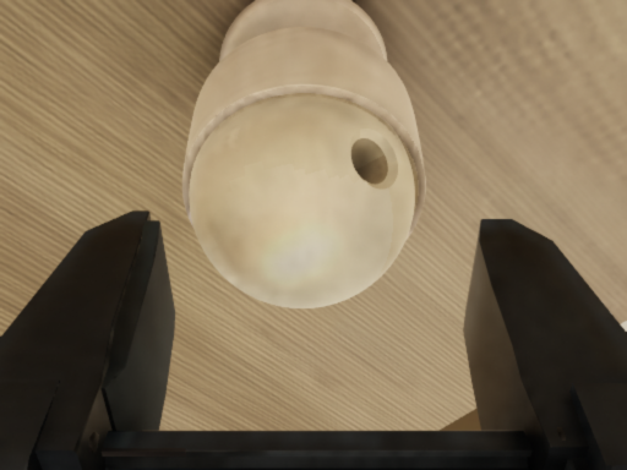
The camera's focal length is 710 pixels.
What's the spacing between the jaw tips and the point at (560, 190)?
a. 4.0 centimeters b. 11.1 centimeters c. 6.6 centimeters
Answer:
b
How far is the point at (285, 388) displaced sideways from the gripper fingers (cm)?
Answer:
Left 1.1 centimeters.
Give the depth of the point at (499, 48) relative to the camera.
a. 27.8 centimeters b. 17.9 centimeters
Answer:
b
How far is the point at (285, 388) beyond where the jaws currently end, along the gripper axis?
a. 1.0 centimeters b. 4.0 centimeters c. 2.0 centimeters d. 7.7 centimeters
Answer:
d
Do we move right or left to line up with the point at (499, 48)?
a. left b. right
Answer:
b
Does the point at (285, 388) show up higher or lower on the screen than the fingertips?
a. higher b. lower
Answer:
b
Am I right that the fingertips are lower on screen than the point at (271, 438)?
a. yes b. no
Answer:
b
